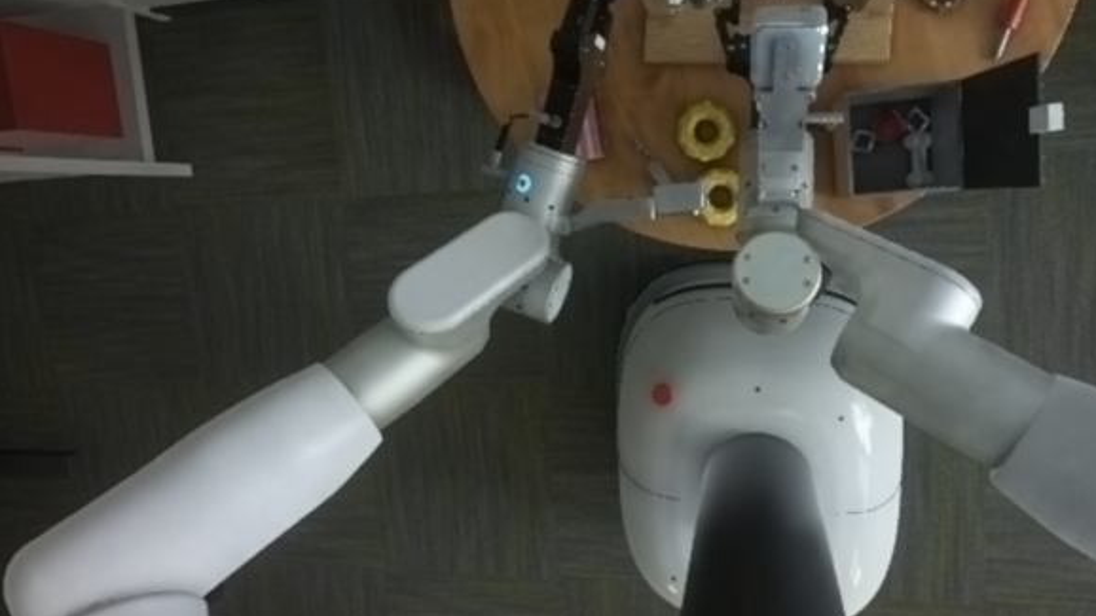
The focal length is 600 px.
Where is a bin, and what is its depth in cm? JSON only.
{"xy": [1002, 143], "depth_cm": 43.4}
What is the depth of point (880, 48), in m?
0.54
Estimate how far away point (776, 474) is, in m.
0.79
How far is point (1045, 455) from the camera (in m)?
0.32
